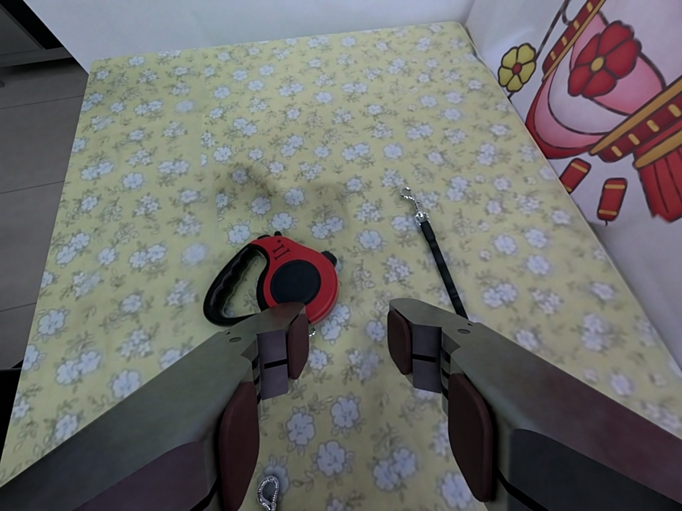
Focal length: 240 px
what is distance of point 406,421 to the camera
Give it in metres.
0.212 metres.
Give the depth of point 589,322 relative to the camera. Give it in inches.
9.6 inches.
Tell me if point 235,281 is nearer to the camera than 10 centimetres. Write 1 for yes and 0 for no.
0
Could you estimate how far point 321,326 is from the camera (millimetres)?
239 millimetres.
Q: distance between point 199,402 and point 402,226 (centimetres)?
25.0 centimetres.
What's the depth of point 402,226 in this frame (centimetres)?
27.9 centimetres.
